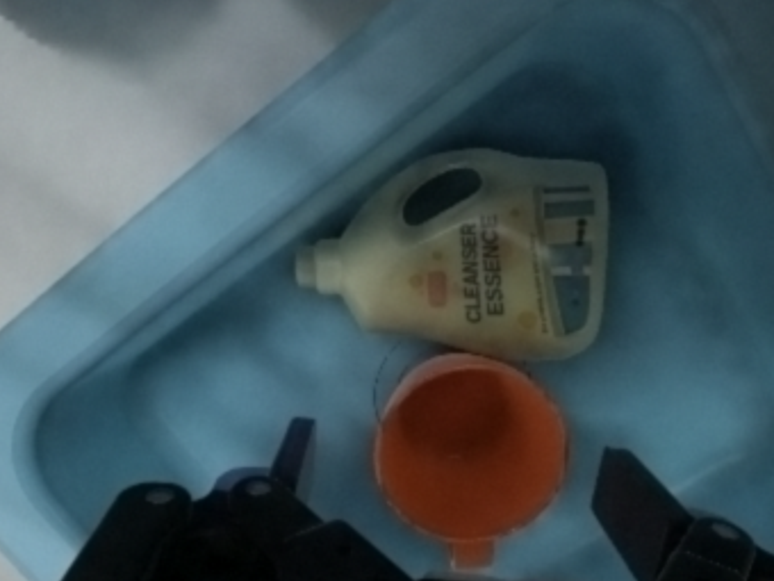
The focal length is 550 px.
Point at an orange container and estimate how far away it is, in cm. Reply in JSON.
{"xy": [470, 436], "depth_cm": 20.2}
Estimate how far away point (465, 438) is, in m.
0.203
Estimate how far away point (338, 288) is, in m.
0.172
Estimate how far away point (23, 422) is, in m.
0.144
